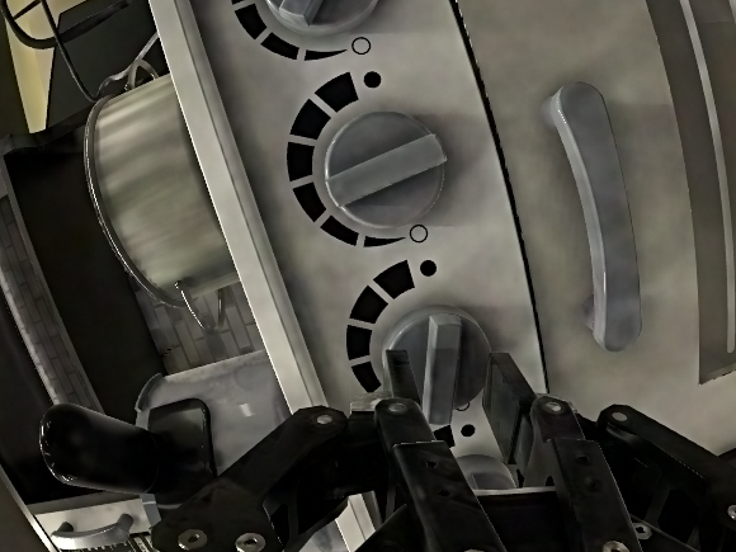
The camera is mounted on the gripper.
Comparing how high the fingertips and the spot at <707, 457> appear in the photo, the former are higher.
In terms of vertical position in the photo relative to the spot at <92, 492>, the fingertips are further up.
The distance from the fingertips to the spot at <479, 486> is 5.9cm.
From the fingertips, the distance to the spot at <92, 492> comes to 37.8cm.
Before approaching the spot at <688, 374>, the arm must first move 12.5cm to the right and 1.3cm down.
